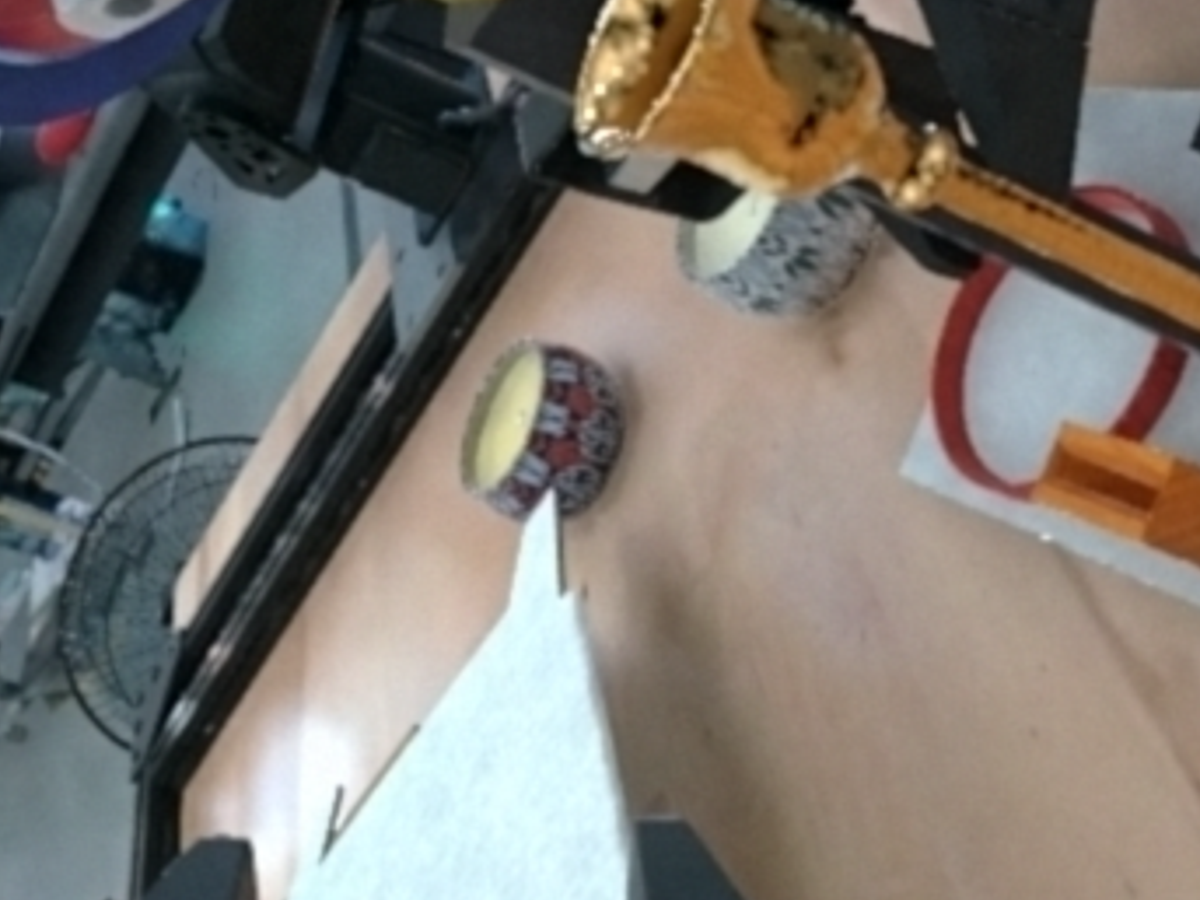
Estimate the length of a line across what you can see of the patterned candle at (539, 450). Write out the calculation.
Actual size: about 6.1 cm
Opposite edges: (516, 521), (574, 346)
Size in pixels = sqrt((574 - 516)^2 + (521 - 346)^2) = 184 px
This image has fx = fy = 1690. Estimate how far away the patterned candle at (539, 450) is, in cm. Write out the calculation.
Distance from the camera = focal length * actual size / size in pixels = 1690 * 6.1 / 184 = 56.0 cm
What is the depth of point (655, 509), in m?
0.528
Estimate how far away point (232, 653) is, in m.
0.806
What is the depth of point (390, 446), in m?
0.752
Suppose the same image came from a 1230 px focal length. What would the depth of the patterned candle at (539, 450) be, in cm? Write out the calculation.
Distance from the camera = focal length * actual size / size in pixels = 1230 * 6.1 / 184 = 40.8 cm
